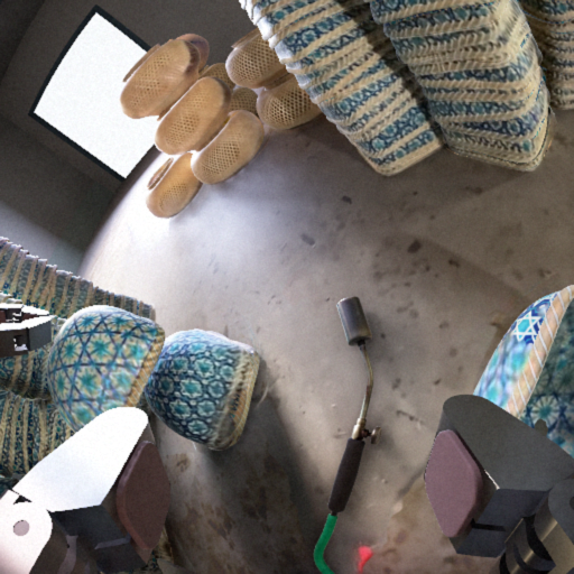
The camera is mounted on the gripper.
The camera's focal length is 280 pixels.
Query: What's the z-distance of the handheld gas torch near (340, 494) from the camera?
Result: 31.2 cm
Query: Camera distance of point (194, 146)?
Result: 90.3 cm
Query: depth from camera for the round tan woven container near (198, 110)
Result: 76.8 cm
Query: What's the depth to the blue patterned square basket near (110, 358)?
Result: 29.6 cm
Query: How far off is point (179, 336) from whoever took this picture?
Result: 50.0 cm
